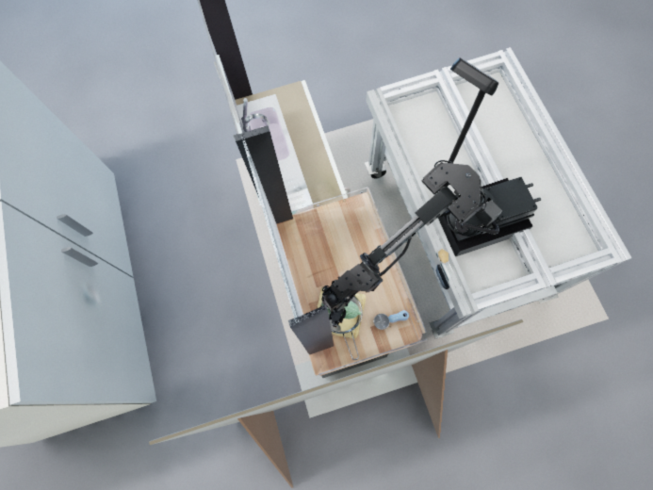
[INFO] the spot at [148, 485] camera depth: 141 cm
[INFO] the long white strip seen at [323, 139] depth estimate: 129 cm
[INFO] deeper object, the spot at [604, 383] vs the spot at [210, 157]: the spot at [210, 157]
[INFO] the spot at [224, 351] range from camera: 154 cm
